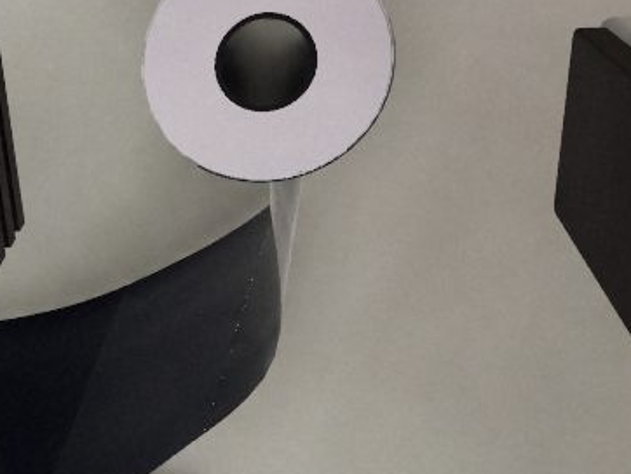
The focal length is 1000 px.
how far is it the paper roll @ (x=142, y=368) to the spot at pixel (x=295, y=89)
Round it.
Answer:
approx. 7 cm
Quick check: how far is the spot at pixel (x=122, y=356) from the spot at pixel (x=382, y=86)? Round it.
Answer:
approx. 8 cm
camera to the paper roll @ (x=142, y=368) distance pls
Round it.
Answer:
approx. 17 cm
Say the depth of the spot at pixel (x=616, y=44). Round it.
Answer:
approx. 10 cm
